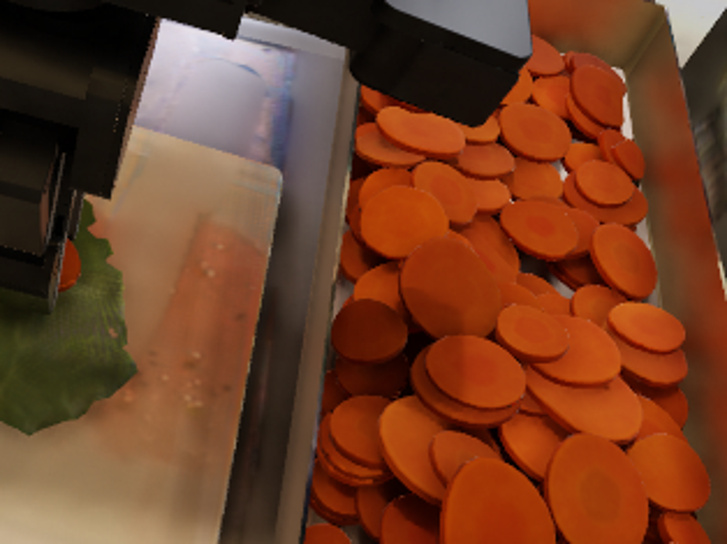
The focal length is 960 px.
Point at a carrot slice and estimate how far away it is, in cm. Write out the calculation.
Position in the image: (591, 415)
Opposite edges: (530, 396), (643, 416)
Size in the image = sqrt((643 - 530)**2 + (416 - 396)**2) = 115 px
Actual size ~ 4.4 cm
Distance = focal length * actual size / size in the image = 960 * 4.4 / 115 = 36.7 cm
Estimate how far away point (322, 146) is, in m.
0.474
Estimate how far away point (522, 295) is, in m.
0.410
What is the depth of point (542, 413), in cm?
36.3
